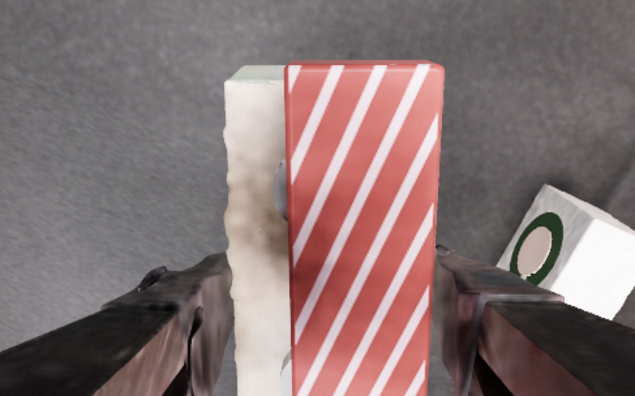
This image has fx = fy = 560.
### What is the depth value of the surface at (134, 215), in inches? Use a full sentence.
Along the camera's viewing axis, the surface at (134, 215) is 7.3 inches out.

### What is the depth value of the striped box seen at (346, 171), in inches? Use a full sentence.
Along the camera's viewing axis, the striped box seen at (346, 171) is 3.1 inches out.

### What is the depth value of the surface at (352, 297), in inches? Use a full sentence.
Along the camera's viewing axis, the surface at (352, 297) is 3.3 inches out.

### What is the depth value of the surface at (243, 338), in inches? Use a full sentence.
Along the camera's viewing axis, the surface at (243, 338) is 4.0 inches out.

### What is the depth value of the surface at (368, 295), in inches? Use a full sentence.
Along the camera's viewing axis, the surface at (368, 295) is 3.3 inches out.

### What is the depth value of the surface at (455, 177), in inches? Use a full sentence.
Along the camera's viewing axis, the surface at (455, 177) is 7.1 inches out.

### Give me the depth of the surface at (204, 134). Measure in inches. Use a full sentence.
Seen from the camera, the surface at (204, 134) lies at a depth of 7.0 inches.

